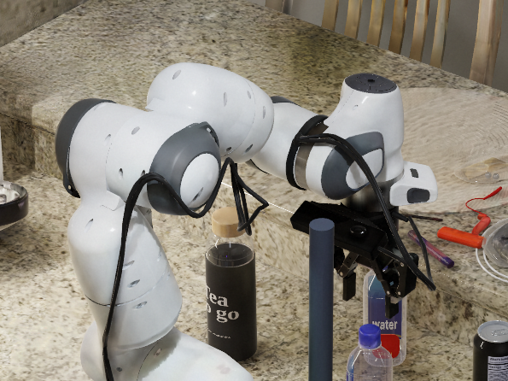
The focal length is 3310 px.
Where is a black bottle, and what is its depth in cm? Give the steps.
Location: (228, 260)
Endpoints: (205, 297), (256, 296)
Span in pixels = sqrt((256 - 205)^2 + (297 - 296)^2) = 51 px
Real span: about 7.2 cm
Distance = focal length * real span / span in pixels = 3310 * 7.2 / 51 = 467.3 cm
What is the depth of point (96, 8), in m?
5.461
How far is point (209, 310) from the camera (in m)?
4.739
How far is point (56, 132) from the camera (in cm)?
397.6
